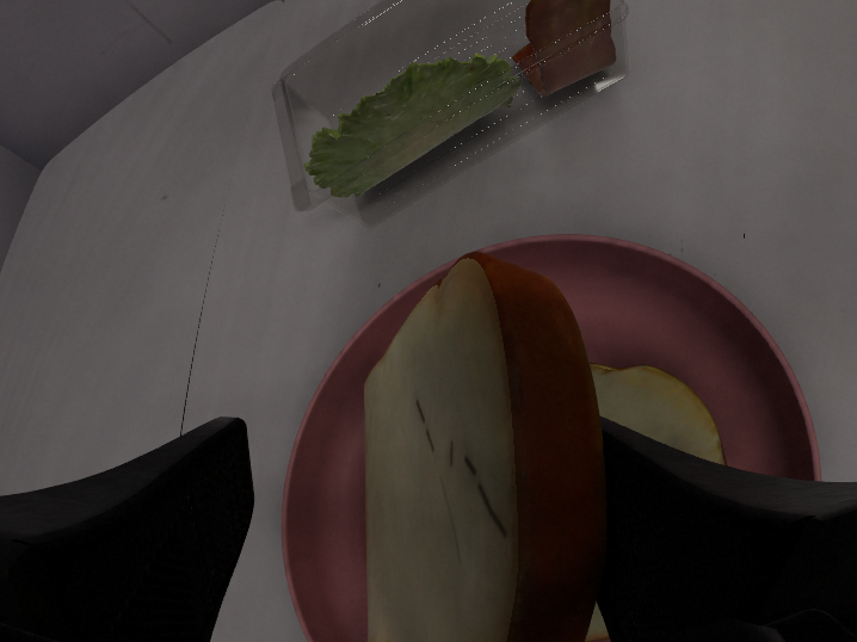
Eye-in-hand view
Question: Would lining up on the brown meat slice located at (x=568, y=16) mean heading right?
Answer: yes

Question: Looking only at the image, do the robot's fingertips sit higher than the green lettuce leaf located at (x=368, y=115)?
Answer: no

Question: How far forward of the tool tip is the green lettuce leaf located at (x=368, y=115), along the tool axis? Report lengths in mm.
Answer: 132 millimeters

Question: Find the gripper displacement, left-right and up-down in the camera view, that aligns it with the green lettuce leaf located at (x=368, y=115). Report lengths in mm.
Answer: left by 12 millimeters; up by 87 millimeters

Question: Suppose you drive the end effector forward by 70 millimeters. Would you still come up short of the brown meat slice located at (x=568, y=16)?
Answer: yes

